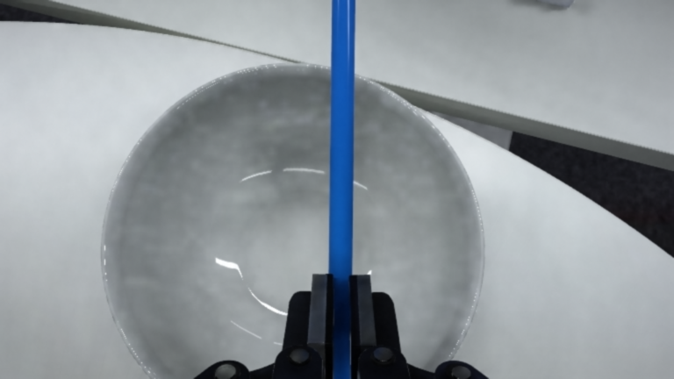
* **the spot at x=196, y=58 camera range:** 326 mm
* **distance from camera to the spot at x=500, y=194:** 308 mm
* **distance from the spot at x=196, y=58 to the spot at x=552, y=200:** 220 mm
* **the spot at x=552, y=200 depth:** 308 mm
* **the spot at x=641, y=63 z-depth:** 328 mm
* **sensor-to-spot at x=546, y=175 distance:** 310 mm
